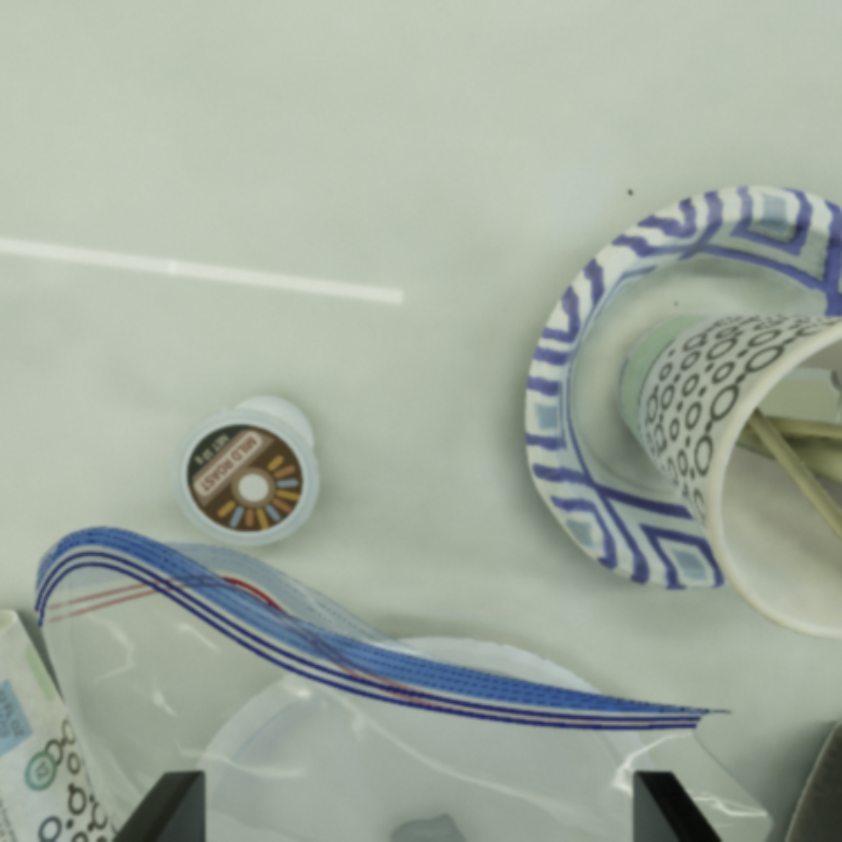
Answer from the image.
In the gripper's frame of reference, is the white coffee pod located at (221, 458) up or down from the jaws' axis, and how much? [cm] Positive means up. 6.4
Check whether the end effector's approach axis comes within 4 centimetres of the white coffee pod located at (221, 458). no
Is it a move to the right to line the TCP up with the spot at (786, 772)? yes
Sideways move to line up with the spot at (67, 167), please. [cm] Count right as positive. -12.9
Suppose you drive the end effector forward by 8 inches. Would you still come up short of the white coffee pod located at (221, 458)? no
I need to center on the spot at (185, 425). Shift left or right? left
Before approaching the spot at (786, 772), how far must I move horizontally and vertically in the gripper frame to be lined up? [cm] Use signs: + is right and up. (18.6, -10.2)
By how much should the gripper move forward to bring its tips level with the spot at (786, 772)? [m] 0.206
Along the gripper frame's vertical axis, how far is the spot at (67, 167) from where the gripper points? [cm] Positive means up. 16.9
